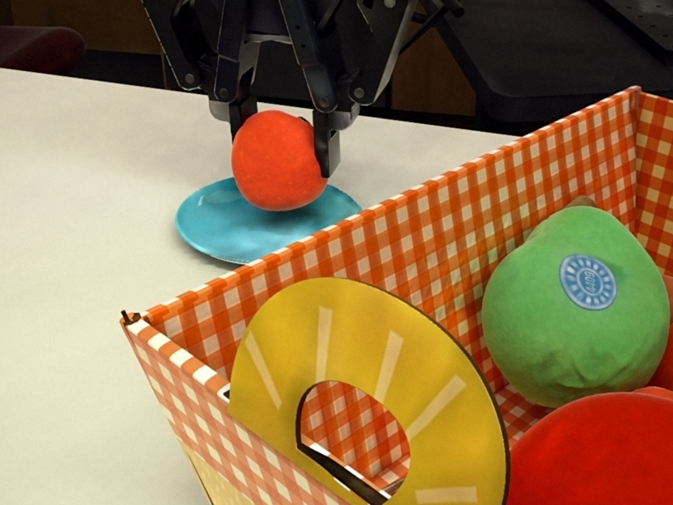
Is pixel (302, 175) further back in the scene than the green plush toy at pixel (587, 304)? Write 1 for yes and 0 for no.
1

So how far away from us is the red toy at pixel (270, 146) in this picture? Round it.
0.50 metres

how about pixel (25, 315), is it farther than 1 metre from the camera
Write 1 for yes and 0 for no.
0

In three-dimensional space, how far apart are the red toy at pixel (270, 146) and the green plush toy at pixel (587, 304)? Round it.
0.21 metres

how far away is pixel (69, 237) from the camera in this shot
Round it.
0.53 metres

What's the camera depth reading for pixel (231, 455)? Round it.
0.27 metres

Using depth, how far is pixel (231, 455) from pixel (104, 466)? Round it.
0.12 metres

